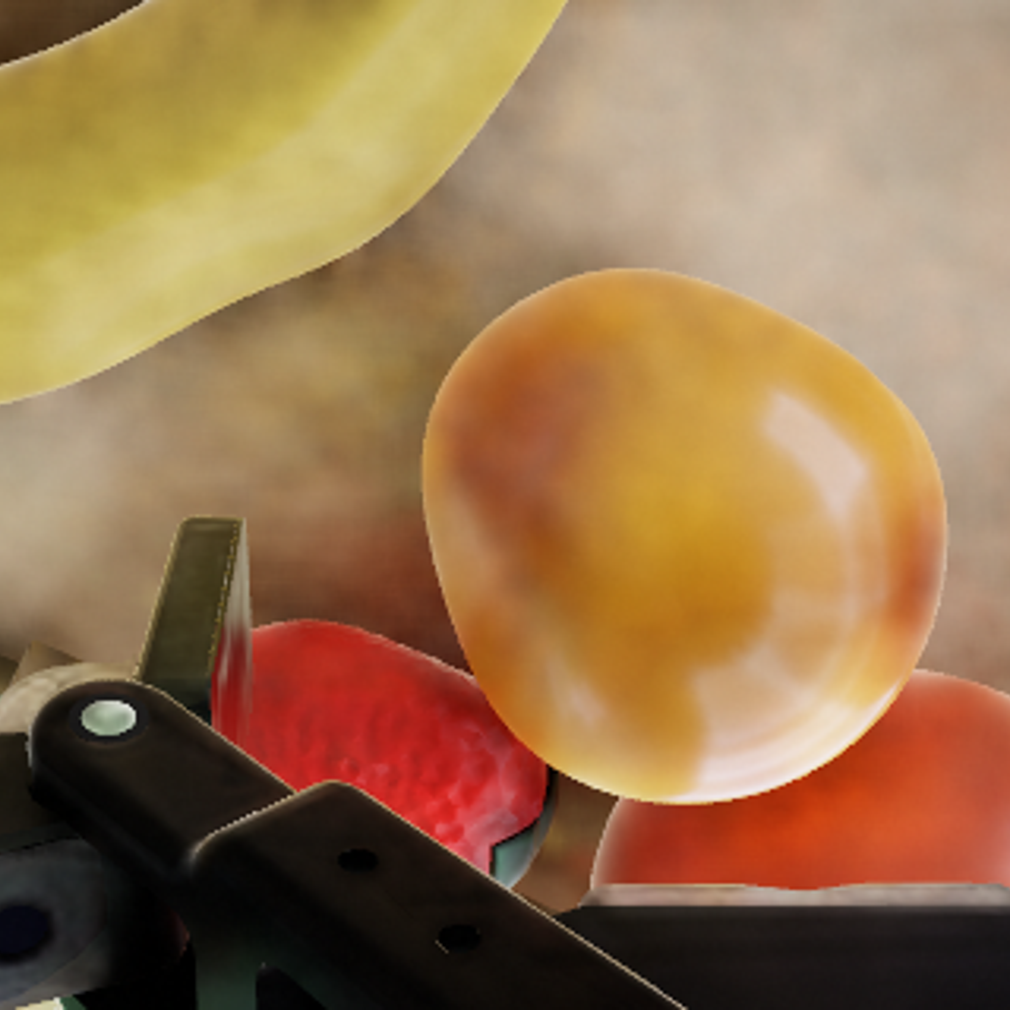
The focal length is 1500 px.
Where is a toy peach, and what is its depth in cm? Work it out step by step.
Location: (771, 566)
Opposite edges: (684, 275), (684, 804)
Size in pixels = 804 − 275 = 529 px
Actual size ≈ 5.6 cm
Depth = focal length × actual size / size in pixels = 1500 × 5.6 / 529 = 15.9 cm
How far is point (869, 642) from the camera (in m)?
0.152
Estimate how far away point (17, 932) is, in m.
0.112
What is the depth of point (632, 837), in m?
0.188
